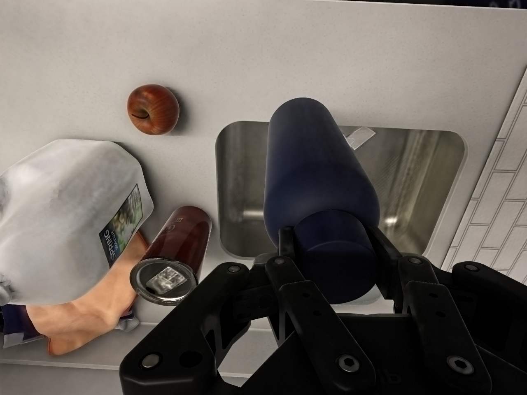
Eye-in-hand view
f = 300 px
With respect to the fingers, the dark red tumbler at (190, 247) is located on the left.
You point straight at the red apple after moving one hundred eighty-six millimetres to the left and eighty-one millimetres up.
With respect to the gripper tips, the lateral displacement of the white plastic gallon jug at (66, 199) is two hundred fifty-two millimetres to the left.
